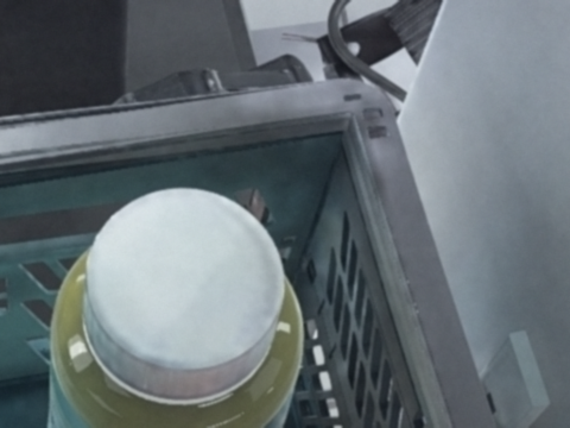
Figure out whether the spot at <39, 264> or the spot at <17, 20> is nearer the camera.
the spot at <17, 20>
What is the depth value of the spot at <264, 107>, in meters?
0.32 m
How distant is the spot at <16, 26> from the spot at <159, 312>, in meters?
1.10 m
